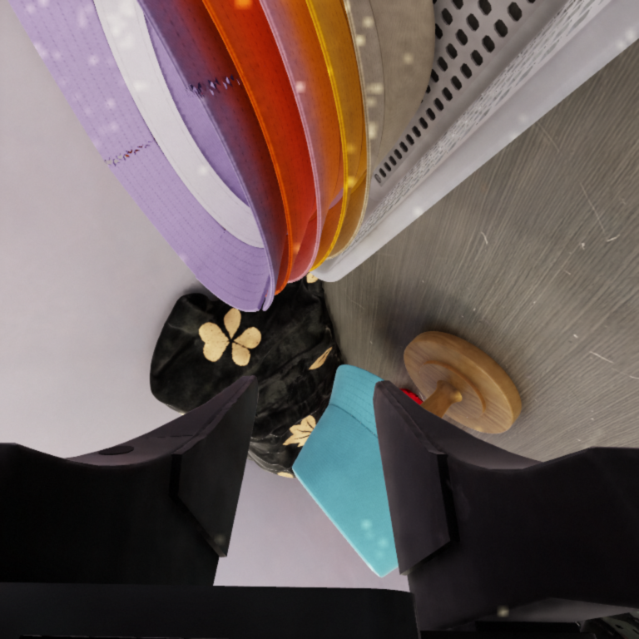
Query: Report the depth value at point (250, 42). Measure in inches. Answer in JSON.
Result: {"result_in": 5}
Query: how far between point (250, 42) and the wooden hat stand at (473, 389)
Measure in inches. Answer in JSON.
Result: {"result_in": 15}
Query: distance camera the wooden hat stand at (473, 389)
Measure in inches. Answer in JSON.
Result: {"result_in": 16}
Query: Please report the distance between the lens and point (333, 433). Measure in inches. Answer in JSON.
Result: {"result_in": 14}
Query: Length of the straight line joining point (163, 299) and point (517, 364)? Measure in inches. Answer in JSON.
Result: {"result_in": 19}
Query: Distance, point (461, 577) to point (417, 275)? Measure in inches. Answer in JSON.
Result: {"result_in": 14}
Query: Is point (417, 275) set back farther from the camera than point (461, 577)? Answer in JSON.
Result: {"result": true}
Query: For this image, determine the depth of point (517, 364). Measure in inches. Answer in JSON.
Result: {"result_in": 14}
